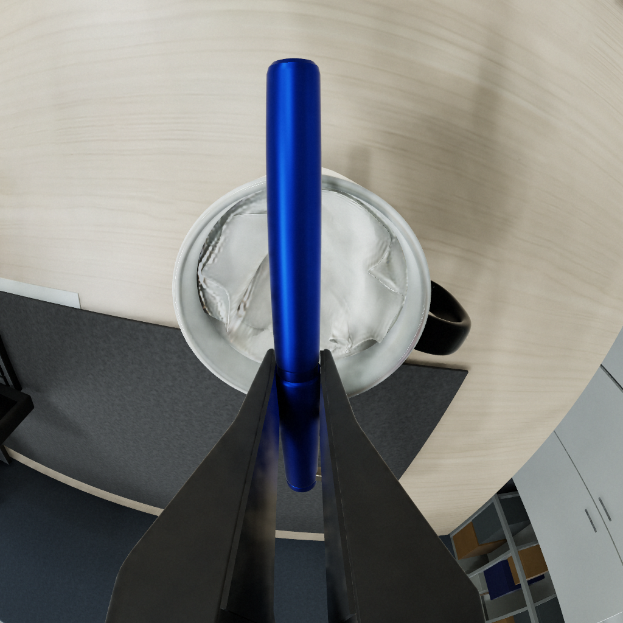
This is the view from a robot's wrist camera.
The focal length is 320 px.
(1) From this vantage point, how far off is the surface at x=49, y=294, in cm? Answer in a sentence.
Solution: Along the camera's viewing axis, the surface at x=49, y=294 is 19.0 cm out.
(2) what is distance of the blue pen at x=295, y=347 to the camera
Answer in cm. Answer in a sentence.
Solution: The picture puts the blue pen at x=295, y=347 at a depth of 7.7 cm.
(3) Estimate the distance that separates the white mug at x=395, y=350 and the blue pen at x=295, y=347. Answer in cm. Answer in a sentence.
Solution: The white mug at x=395, y=350 and the blue pen at x=295, y=347 are 4.8 cm apart.
